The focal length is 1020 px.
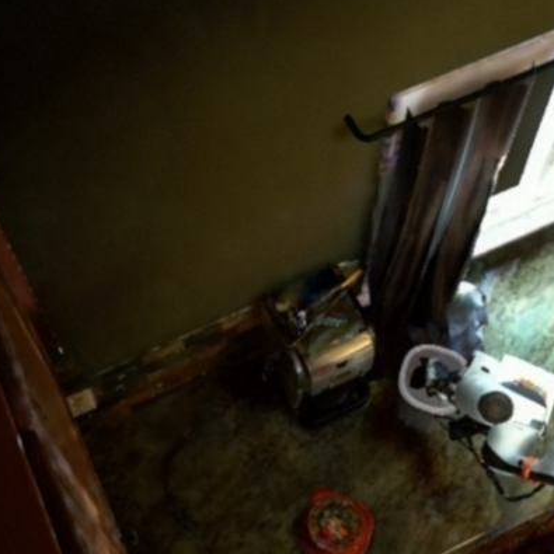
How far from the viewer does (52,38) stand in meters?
1.336

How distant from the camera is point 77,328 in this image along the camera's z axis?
80.55 inches

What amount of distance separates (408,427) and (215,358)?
1.631 ft

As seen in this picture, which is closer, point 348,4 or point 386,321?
point 348,4

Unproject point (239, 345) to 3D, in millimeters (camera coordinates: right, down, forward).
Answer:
(-91, 165, 2468)

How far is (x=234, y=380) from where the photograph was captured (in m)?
2.558

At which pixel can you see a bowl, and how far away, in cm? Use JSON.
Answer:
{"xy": [334, 508], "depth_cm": 238.6}

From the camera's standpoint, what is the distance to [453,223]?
2.283m

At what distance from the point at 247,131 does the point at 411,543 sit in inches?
44.56

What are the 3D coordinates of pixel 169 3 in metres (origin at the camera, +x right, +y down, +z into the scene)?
(-0.147, -0.373, 1.380)

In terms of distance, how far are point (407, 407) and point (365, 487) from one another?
0.226 meters

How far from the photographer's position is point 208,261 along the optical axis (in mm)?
2056

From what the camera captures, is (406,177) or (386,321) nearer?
(406,177)

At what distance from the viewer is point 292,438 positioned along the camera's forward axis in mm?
2490

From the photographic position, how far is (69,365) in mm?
2151

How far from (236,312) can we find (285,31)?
2.960 ft

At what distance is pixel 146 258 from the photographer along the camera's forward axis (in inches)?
76.18
